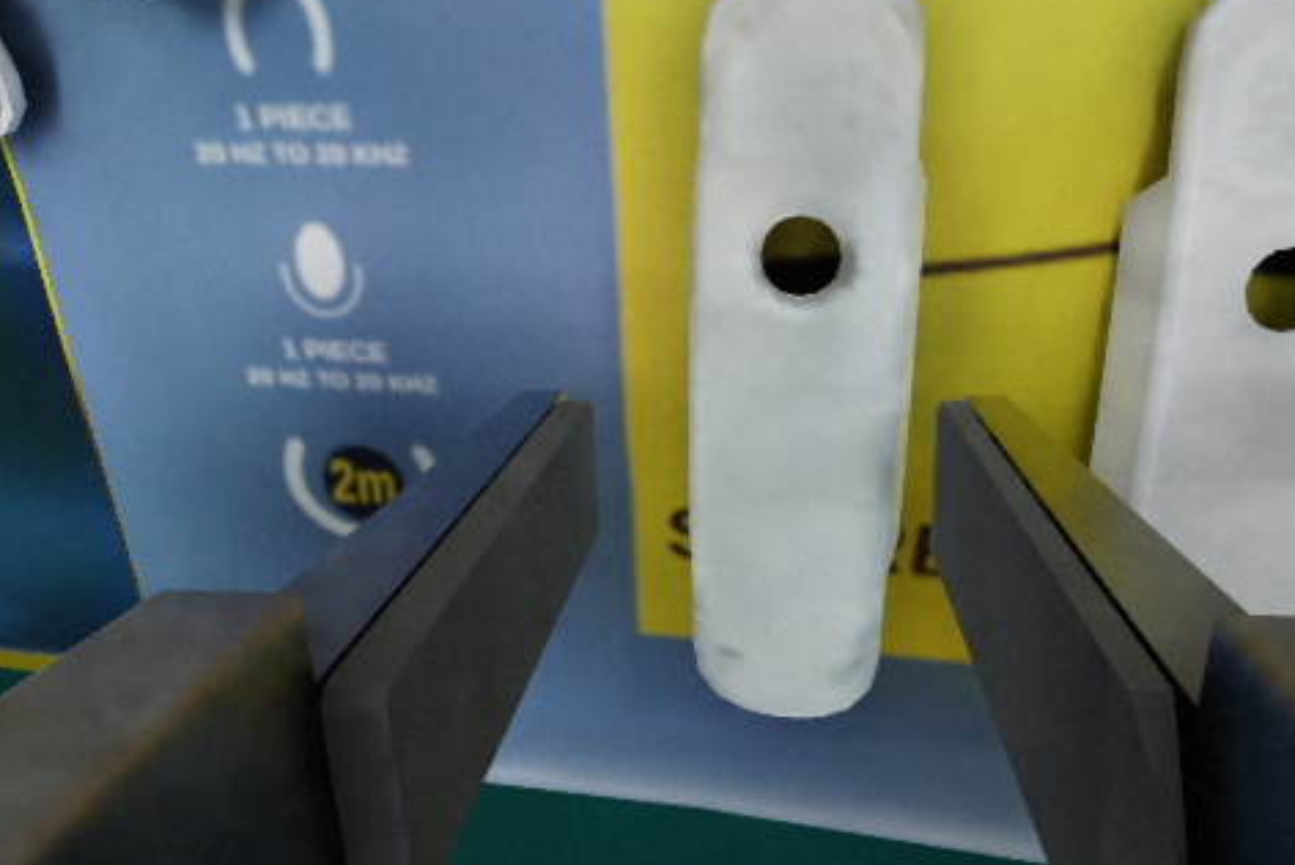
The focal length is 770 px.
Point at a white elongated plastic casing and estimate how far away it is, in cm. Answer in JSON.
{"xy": [780, 512], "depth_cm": 9.1}
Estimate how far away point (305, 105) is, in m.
0.099
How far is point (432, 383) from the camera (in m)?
0.110
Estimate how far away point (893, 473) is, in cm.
8.9
